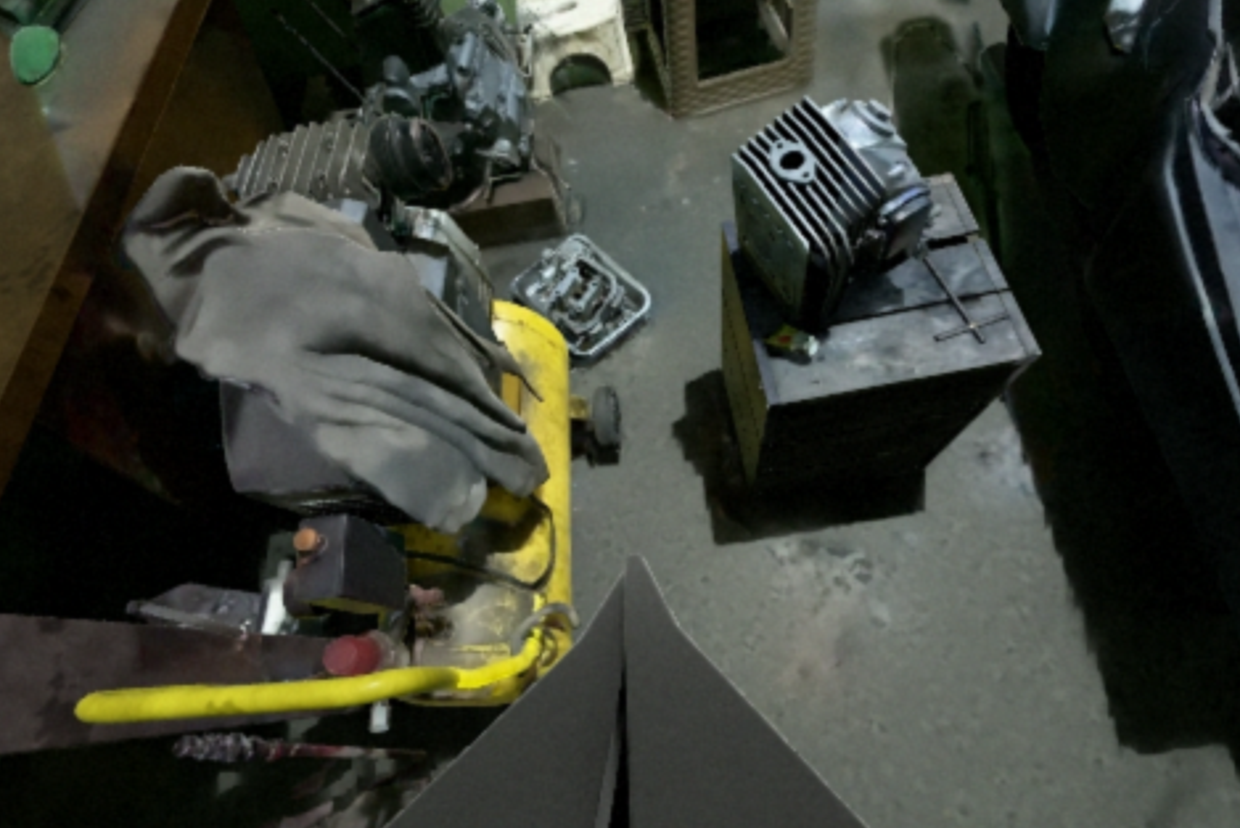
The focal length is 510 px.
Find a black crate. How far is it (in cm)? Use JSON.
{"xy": [810, 403], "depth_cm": 56.7}
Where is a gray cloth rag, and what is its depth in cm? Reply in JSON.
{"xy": [376, 403], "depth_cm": 40.1}
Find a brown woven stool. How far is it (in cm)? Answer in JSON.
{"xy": [680, 85], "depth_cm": 114.4}
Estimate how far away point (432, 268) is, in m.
0.48
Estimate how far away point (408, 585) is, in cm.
48.3
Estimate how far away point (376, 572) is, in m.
0.44
